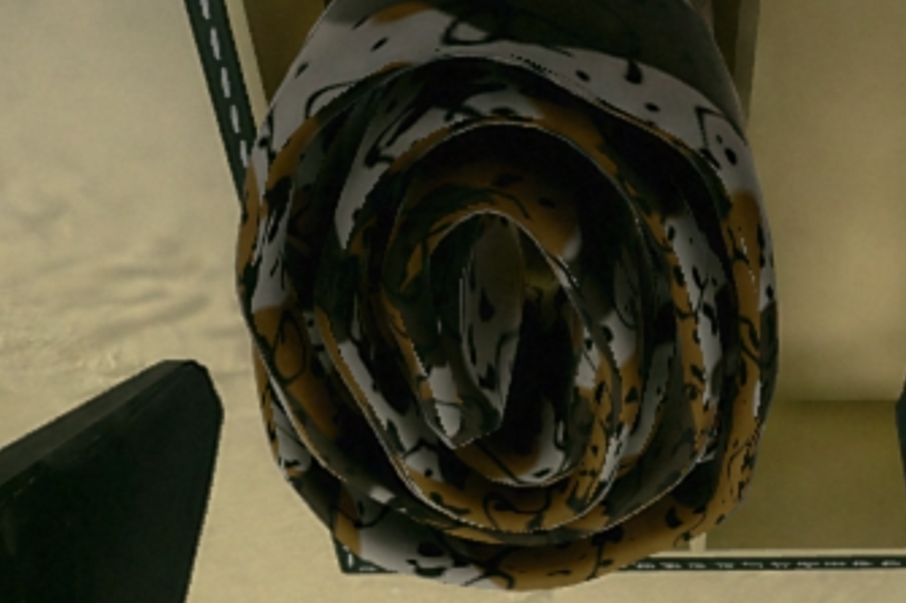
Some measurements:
[request] Compute the lateral displacement of the spot at 504,128 from the center of the fingertips. Use a full sentence.
[reply] The lateral shift required before the jaws line up with the spot at 504,128 is 0.7 cm left.
[request] How far forward of the tool tip is the dark rolled tie near 555,58, along the tool axis? Use a full sentence.
[reply] Along the gripper's pointing direction, the dark rolled tie near 555,58 lies ahead of the fingertips by 1.3 cm.
[request] What distance lies between the spot at 809,279 and the tips of the gripper? Tell me briefly.
[reply] The spot at 809,279 lies roughly 10.8 cm from the fingertips.
[request] How far is it, along the gripper's heading, from the fingertips to the spot at 504,128? Use a full sentence.
[reply] Depth-wise, along the approach, the spot at 504,128 lies in front of the fingers by 2.0 cm.
